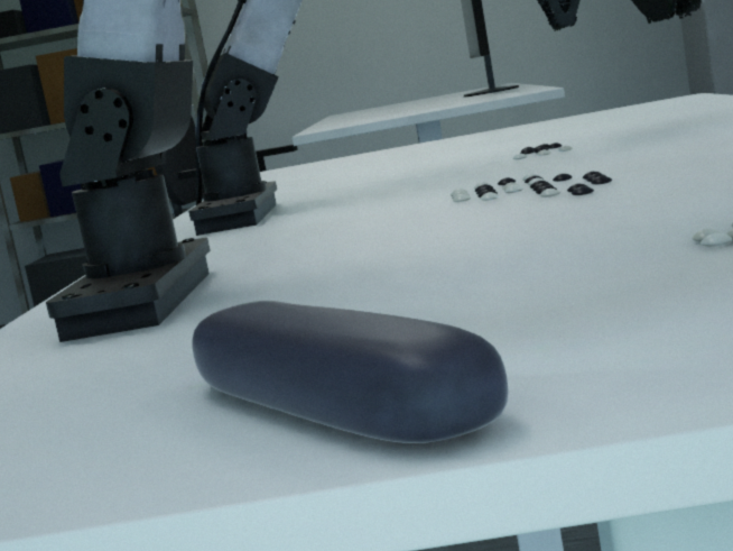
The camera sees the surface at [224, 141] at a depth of 1.19 m.
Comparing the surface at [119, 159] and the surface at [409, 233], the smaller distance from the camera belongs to the surface at [119, 159].
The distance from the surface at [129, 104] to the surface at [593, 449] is 0.46 m.
